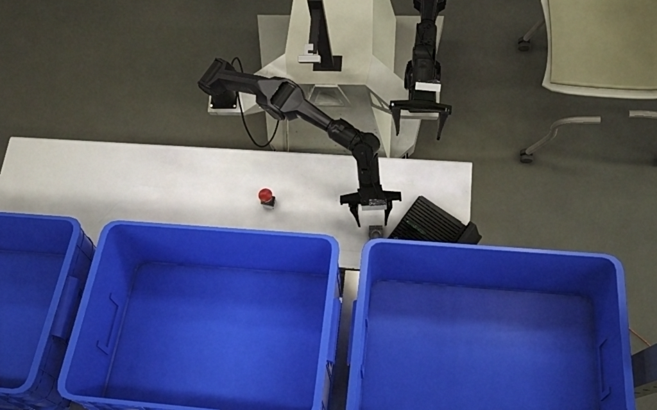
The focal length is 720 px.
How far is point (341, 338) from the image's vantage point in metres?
1.31

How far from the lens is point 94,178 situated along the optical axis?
83.70 inches

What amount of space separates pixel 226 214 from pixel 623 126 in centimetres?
166.8

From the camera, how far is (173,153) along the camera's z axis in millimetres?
2129

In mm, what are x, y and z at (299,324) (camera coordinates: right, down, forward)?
(-55, 224, 1343)

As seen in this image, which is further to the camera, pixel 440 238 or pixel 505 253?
pixel 440 238

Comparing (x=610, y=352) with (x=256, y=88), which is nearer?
(x=610, y=352)

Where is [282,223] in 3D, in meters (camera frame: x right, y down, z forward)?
(-0.130, 0.052, 2.024)

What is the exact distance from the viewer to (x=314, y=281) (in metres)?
1.38

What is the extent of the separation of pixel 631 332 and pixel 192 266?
1.79 metres

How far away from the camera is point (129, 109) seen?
3.04 metres

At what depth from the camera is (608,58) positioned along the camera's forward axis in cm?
238.8

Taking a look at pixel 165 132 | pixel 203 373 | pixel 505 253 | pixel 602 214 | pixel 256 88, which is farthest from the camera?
pixel 165 132

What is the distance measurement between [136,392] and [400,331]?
0.49m

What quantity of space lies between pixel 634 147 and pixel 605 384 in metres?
1.81

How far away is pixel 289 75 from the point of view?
7.369 ft

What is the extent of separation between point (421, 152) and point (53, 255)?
1706 millimetres

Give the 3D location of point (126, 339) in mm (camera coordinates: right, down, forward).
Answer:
(-382, 255, 1357)

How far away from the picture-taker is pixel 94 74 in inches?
122.62

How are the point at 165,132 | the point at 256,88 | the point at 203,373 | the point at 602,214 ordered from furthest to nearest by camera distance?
the point at 165,132
the point at 602,214
the point at 256,88
the point at 203,373

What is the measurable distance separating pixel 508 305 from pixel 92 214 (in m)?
1.28

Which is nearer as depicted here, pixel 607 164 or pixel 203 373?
pixel 203 373

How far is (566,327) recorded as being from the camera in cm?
130.0
